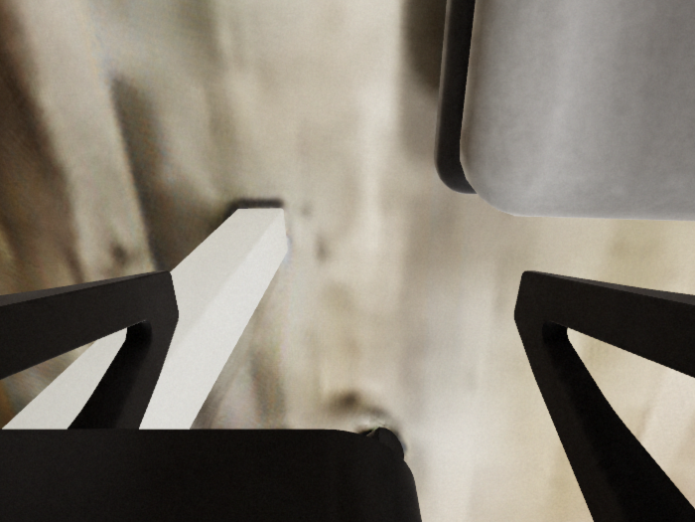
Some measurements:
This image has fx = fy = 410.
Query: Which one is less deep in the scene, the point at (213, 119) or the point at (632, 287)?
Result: point at (632, 287)
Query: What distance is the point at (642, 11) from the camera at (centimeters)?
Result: 17.3
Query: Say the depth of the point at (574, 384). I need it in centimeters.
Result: 8.6
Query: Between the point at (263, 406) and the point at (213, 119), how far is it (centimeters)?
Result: 38.0
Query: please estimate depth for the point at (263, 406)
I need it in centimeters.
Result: 57.0
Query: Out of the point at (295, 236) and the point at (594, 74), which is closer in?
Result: point at (594, 74)
